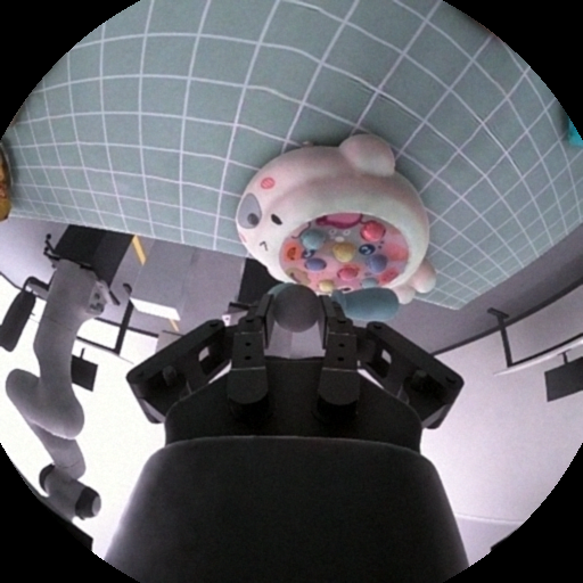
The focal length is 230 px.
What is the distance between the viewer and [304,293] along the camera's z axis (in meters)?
0.150

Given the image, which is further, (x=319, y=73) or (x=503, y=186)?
(x=503, y=186)

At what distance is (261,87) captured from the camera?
12.1cm

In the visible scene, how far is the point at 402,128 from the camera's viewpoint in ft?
0.453

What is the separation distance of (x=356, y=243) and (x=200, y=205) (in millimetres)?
177

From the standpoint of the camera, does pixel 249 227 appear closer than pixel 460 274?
Yes

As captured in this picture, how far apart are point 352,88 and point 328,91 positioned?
1.9cm

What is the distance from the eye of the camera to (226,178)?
0.201 metres

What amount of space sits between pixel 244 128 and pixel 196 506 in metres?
0.216

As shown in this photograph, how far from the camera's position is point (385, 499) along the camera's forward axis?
0.060 feet

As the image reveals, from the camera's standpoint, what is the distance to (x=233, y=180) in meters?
0.204

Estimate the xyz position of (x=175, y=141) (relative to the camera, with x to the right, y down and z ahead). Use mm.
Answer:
(-108, -140, 160)

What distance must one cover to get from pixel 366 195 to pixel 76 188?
358mm

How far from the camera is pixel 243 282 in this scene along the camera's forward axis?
47.9 cm

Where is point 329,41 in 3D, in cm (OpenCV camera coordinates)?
(2.6, -17.1, 8.4)

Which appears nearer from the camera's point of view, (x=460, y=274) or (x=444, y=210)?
(x=444, y=210)

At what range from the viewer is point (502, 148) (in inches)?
4.63
